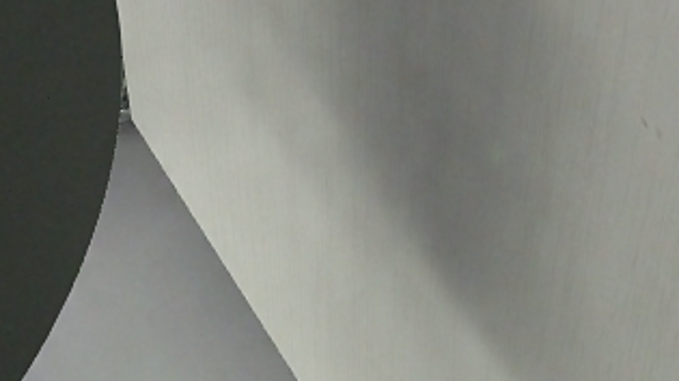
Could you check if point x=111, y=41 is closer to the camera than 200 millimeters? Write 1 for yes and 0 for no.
0
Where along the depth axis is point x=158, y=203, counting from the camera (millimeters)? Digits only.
887
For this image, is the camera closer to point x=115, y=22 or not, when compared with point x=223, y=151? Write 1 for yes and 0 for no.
1
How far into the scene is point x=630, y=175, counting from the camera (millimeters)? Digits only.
358
